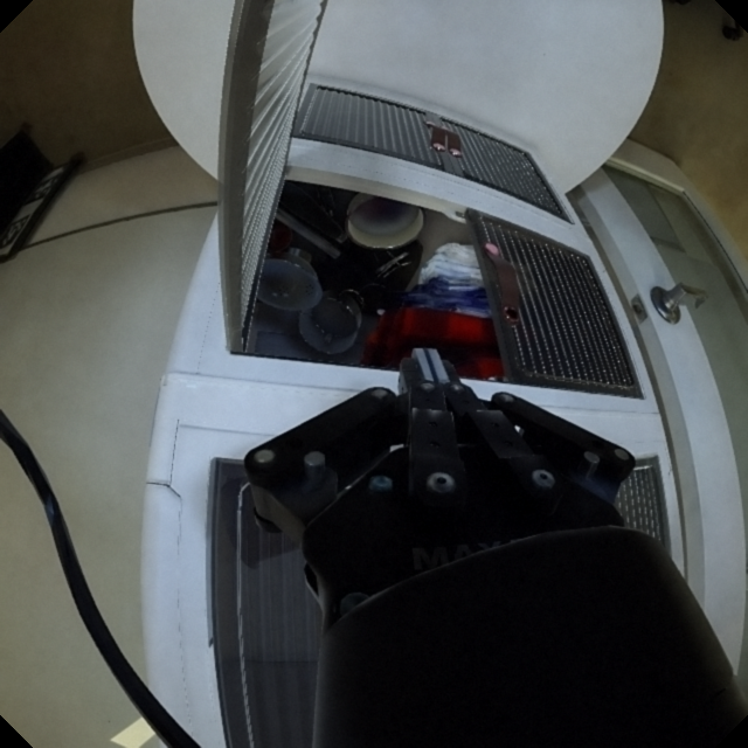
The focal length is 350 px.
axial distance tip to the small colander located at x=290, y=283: 30 centimetres.
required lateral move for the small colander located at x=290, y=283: Left.
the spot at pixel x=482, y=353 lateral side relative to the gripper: Right.
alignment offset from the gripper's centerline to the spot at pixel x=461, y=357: 8 centimetres right, then 8 centimetres down.
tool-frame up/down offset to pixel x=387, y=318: 5 centimetres down.
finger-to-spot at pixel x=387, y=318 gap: 24 centimetres.
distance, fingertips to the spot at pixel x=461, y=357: 23 centimetres.
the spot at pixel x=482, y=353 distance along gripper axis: 21 centimetres.
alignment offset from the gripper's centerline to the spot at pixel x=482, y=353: 11 centimetres right, then 8 centimetres down.
